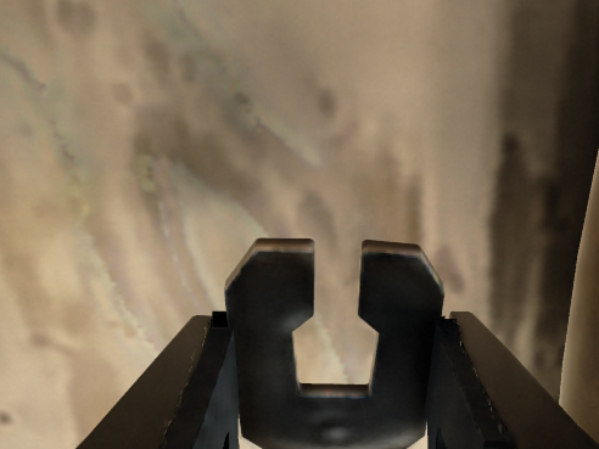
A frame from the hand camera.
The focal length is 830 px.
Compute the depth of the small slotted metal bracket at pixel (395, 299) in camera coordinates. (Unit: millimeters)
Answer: approximately 91 mm
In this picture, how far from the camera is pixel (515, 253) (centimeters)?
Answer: approximately 14.4 cm
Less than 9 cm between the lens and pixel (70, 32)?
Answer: no
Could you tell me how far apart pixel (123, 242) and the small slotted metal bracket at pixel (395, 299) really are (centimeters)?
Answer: approximately 6.7 cm
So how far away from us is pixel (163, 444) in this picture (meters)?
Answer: approximately 0.067 m
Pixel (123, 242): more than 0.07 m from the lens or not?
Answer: yes
